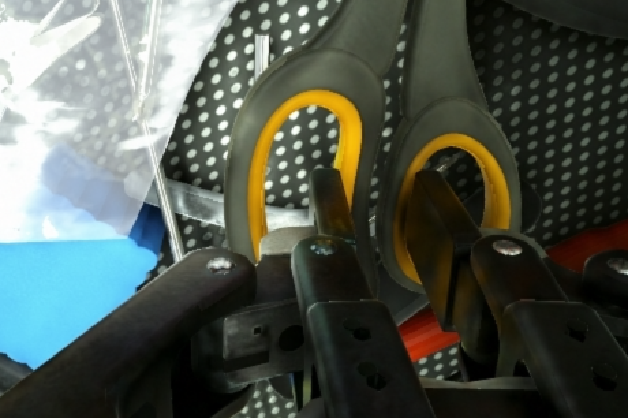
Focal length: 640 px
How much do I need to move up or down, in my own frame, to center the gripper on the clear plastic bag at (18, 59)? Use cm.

up by 3.1

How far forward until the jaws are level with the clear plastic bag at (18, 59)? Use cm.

2.7

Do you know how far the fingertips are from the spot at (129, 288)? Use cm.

8.7

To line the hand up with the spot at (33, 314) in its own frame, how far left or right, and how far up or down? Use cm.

left by 10.1, down by 5.2

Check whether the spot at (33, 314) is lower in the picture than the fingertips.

yes

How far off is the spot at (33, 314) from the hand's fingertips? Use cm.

11.8

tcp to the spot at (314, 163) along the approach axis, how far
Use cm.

5.8

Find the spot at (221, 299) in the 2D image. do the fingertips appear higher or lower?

higher

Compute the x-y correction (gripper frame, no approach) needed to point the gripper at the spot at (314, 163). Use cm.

left by 1.0, down by 1.3

